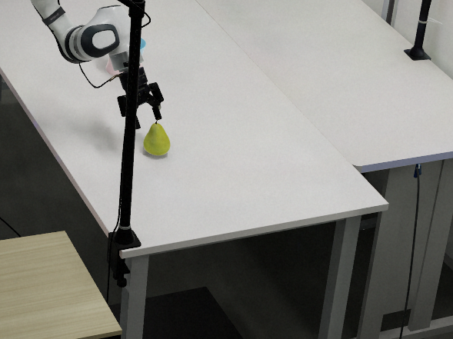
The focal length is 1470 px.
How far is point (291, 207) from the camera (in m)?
4.060
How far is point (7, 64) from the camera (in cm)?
458.9
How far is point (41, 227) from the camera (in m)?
5.184
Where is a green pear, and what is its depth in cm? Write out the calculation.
Pixel: (155, 147)
Edge pixels: (150, 129), (162, 155)
Apparent size = sqrt((162 - 150)^2 + (155 - 129)^2) = 29 px
Physical size ≈ 8.3 cm
Distance from the camera = focal length * physical size / apparent size = 1470 * 8.3 / 29 = 420.7 cm
